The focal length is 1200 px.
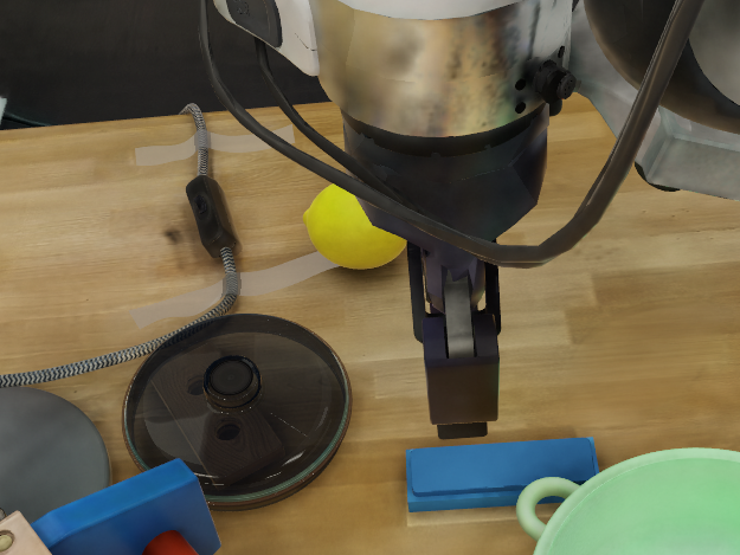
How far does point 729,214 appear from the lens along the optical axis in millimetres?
720

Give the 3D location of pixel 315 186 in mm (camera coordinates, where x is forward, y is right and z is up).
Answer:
(773, -35, 59)

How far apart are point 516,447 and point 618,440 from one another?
5.6 centimetres

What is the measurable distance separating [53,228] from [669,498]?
424 mm

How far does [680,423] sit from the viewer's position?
0.62m

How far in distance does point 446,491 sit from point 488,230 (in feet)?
0.66

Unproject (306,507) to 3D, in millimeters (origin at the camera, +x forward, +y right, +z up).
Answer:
(606, -32, -116)

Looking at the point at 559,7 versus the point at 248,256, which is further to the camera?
the point at 248,256

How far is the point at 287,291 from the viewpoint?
711 millimetres

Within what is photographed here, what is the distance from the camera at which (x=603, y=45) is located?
0.29m

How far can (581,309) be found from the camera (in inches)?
26.74

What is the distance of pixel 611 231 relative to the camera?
2.361 ft

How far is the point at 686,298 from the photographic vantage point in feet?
2.22

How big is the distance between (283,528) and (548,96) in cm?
30.3

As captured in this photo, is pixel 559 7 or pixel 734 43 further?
pixel 559 7

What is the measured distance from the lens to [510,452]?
1.969 feet

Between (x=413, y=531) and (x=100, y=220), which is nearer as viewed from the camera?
(x=413, y=531)
